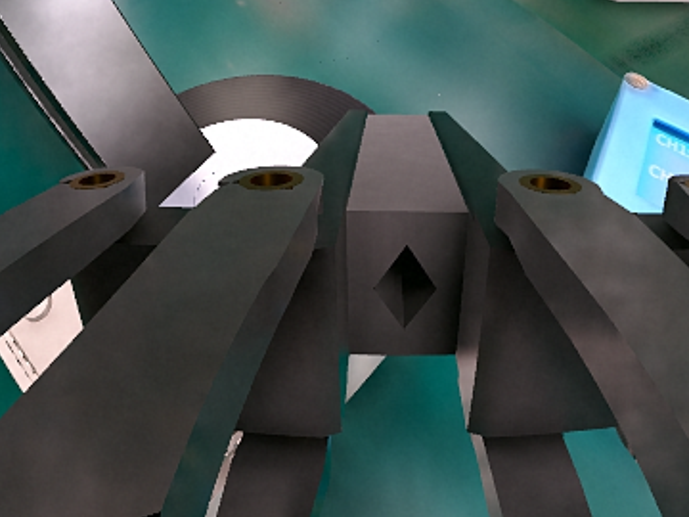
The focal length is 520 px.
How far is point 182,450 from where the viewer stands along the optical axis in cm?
1.7

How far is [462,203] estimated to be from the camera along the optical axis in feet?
0.19

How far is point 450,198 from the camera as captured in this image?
0.06 metres

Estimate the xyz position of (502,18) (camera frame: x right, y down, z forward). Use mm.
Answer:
(88, -133, 259)

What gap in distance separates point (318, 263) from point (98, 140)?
0.219 feet

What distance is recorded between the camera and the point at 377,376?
0.17 meters

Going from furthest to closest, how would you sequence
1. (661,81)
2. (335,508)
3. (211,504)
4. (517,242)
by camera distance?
(661,81)
(335,508)
(211,504)
(517,242)

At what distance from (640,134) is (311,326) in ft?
0.50

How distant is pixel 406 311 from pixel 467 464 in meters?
0.11

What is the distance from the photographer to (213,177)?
0.483ft

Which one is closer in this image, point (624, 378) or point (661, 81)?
point (624, 378)

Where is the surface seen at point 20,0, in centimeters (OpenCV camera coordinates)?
(-6.0, -4.4, 7.3)

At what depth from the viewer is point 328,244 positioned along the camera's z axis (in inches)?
1.77

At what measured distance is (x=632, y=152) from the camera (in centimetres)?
14.7

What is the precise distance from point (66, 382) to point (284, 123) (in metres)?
0.14

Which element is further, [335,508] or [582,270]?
[335,508]

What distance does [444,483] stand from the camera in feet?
0.49

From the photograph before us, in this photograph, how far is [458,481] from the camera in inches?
5.83

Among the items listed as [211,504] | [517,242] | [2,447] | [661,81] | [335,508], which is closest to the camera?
[2,447]

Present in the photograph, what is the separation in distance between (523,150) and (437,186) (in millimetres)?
164

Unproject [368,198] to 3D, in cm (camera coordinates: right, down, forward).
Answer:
(0.3, -0.7, 6.0)

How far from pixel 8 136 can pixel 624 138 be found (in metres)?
0.29

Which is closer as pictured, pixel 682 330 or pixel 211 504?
pixel 682 330
